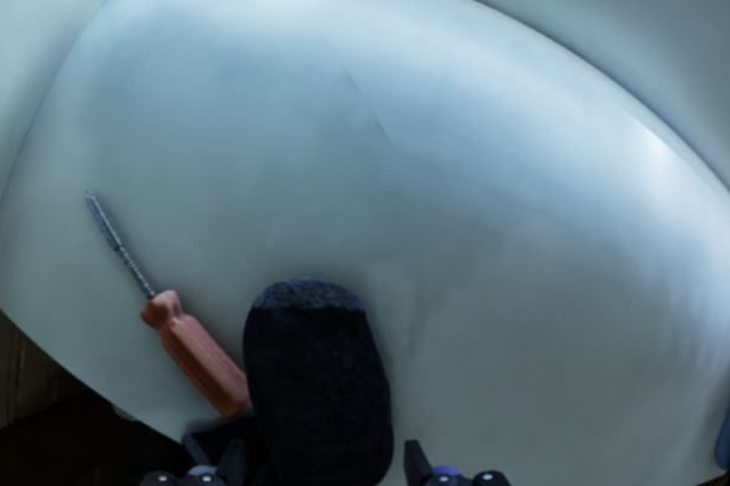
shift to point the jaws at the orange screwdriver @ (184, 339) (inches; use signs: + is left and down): [3, -2]
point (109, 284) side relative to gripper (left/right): left
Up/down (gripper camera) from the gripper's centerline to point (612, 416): down
